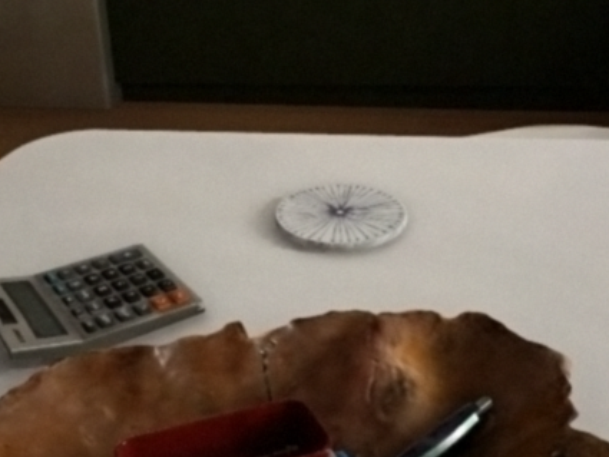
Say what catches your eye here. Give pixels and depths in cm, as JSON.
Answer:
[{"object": "white round coaster", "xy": [327, 227], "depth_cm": 71.6}, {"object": "grey calculator", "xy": [121, 290], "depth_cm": 62.8}]

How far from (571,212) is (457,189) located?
0.09 meters

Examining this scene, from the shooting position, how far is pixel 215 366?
1.700 ft

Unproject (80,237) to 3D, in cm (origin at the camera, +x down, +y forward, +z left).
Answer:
(0.8, 72.6, 18.3)

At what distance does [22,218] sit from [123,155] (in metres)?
0.14

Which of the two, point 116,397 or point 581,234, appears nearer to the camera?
point 116,397

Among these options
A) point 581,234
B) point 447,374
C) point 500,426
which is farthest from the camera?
point 581,234

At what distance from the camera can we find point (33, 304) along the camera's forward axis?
0.60 meters

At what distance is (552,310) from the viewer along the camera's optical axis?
2.068 ft

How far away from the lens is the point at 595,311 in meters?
0.63

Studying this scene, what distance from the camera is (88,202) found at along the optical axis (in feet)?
2.56

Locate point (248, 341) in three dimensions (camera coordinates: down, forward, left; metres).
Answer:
(0.064, 0.522, 0.033)

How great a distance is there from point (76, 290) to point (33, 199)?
19.3cm

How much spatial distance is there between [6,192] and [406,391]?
1.490ft

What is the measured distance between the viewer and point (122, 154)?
2.856ft

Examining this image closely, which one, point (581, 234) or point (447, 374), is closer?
point (447, 374)

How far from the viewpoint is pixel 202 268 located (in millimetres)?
680

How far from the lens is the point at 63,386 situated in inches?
19.54
